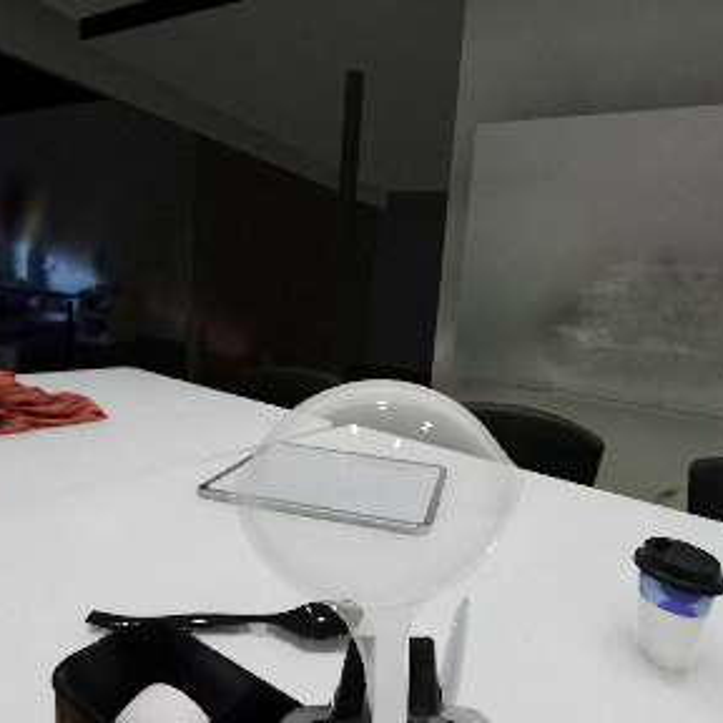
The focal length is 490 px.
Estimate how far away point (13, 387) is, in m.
1.199
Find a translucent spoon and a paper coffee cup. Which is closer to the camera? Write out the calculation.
Translucent spoon: pixel (375, 551), depth: about 8.6 cm
Paper coffee cup: pixel (658, 623), depth: about 46.4 cm
Depths: 8.6 < 46.4
Answer: translucent spoon
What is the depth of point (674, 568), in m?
0.452
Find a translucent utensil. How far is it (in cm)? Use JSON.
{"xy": [448, 676], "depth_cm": 19.6}
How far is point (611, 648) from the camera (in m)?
0.490
